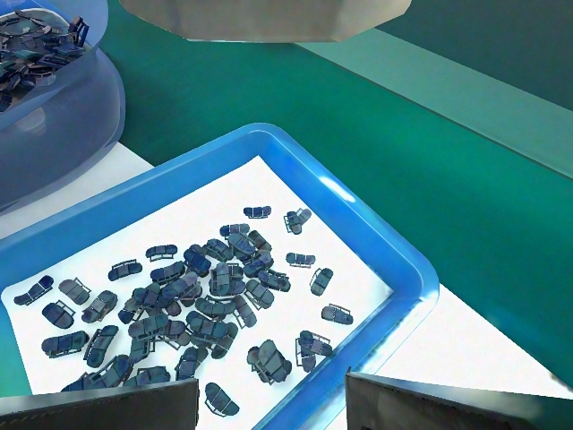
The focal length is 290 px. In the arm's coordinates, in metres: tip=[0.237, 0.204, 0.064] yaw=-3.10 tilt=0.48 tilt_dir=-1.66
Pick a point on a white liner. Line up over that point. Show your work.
White liner: pixel (199, 218)
Going straight down, the gripper lands at: (267, 398)
Offset right in the picture ≈ -0.076 m
Offset up in the picture ≈ 0.157 m
Picture right, in the arm's axes = (cos(yaw), sin(yaw)) = (cos(-3.10), sin(-3.10)) = (-0.999, -0.042)
Picture up, in the arm's axes = (-sin(yaw), cos(yaw)) = (0.042, -0.999)
Move = offset right × picture right + offset up × picture up = -0.076 × (-0.999, -0.042) + 0.157 × (0.042, -0.999) = (0.083, -0.154) m
Goal = tip + move = (0.237, 0.204) + (0.083, -0.154) = (0.320, 0.050) m
Distance to move = √(0.083² + (-0.154)²) = 0.175 m
Already lined up (within 0.02 m)? 0.175 ≥ 0.02, so no
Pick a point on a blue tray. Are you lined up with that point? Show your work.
Blue tray: pixel (141, 190)
Going straight down, the gripper lands at: (267, 398)
Offset right in the picture ≈ -0.127 m
Offset up in the picture ≈ 0.169 m
Picture right, in the arm's axes = (cos(yaw), sin(yaw)) = (cos(-3.10), sin(-3.10)) = (-0.999, -0.042)
Picture up, in the arm's axes = (-sin(yaw), cos(yaw)) = (0.042, -0.999)
Move = offset right × picture right + offset up × picture up = -0.127 × (-0.999, -0.042) + 0.169 × (0.042, -0.999) = (0.134, -0.163) m
Goal = tip + move = (0.237, 0.204) + (0.134, -0.163) = (0.371, 0.041) m
Distance to move = √(0.134² + (-0.163)²) = 0.211 m
Lined up (within 0.02 m)? 0.211 ≥ 0.02, so no
